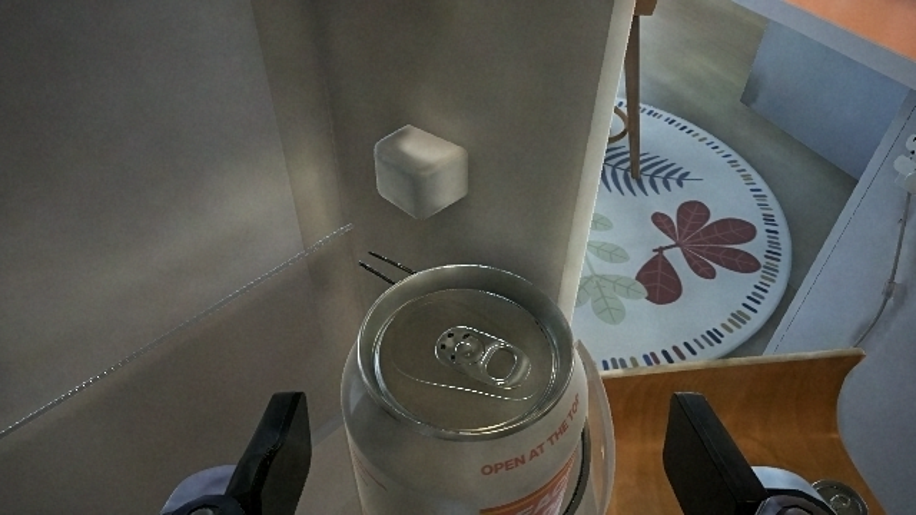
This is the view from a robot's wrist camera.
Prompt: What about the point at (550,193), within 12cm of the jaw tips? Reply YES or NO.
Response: YES

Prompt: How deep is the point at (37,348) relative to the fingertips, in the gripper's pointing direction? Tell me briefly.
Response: About 0.7cm, forward only.

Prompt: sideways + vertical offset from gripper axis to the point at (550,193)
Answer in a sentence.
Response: The sideways and vertical offset from the gripper's axis to the point at (550,193) is 1.6cm to the right and 5.1cm up.

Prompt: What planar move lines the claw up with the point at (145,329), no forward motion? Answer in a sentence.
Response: Move 10.1cm to the left and 0.5cm up.

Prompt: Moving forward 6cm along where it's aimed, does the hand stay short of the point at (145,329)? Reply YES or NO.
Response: NO

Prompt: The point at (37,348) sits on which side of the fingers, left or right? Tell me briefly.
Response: From what I can see, left.

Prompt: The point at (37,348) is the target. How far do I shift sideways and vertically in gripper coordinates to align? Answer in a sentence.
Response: Move the gripper 11.8cm to the left and 1.1cm up.

